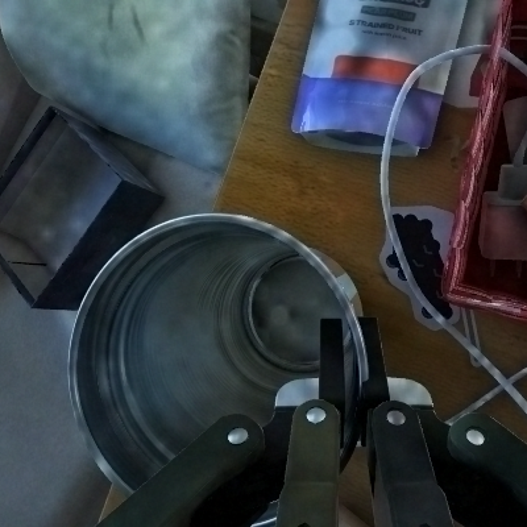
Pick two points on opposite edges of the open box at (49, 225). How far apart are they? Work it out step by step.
Physical span ≈ 32.9 cm
Opposite edges: (8, 277), (113, 146)
Span in pixels = sqrt((113 - 8)^2 + (277 - 146)^2) = 168 px
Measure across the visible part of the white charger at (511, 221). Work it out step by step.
Physical span ≈ 4.4 cm
Opposite edges: (511, 165), (511, 259)
Span in pixels = 259 - 165 = 94 px
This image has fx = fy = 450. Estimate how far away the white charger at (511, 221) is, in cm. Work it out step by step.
Distance = focal length * physical span / span in pixels = 450 * 4.4 / 94 = 21.1 cm
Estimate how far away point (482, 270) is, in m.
0.241
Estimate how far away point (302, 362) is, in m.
0.252
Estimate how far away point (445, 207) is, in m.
0.251
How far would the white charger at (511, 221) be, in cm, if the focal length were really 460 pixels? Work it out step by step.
Distance = focal length * physical span / span in pixels = 460 * 4.4 / 94 = 21.5 cm
